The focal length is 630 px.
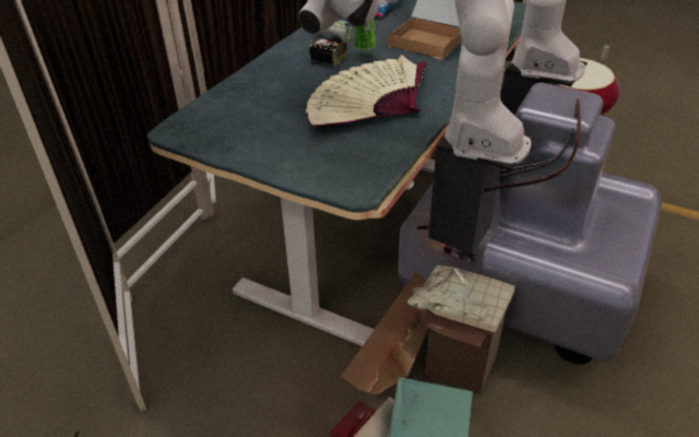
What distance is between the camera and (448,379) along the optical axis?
1.941 metres

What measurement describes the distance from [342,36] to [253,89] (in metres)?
0.405

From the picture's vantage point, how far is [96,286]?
1551 mm

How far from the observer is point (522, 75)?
6.446ft

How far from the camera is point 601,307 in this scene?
1733mm

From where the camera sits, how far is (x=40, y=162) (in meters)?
1.306

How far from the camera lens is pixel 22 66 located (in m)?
1.385

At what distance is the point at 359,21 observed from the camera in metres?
1.655

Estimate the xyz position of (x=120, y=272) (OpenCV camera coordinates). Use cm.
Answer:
(-77.7, 18.4, 213.0)

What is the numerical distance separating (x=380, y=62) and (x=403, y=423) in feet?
3.543

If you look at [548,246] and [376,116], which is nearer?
[376,116]

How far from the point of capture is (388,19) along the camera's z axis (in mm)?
2290

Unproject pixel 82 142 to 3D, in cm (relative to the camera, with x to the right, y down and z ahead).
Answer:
(-79.8, -22.7, 187.4)

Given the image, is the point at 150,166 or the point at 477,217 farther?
the point at 150,166

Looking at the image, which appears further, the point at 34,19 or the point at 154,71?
the point at 154,71

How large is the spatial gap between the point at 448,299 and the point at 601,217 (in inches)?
23.38

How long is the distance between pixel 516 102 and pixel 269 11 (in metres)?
1.161

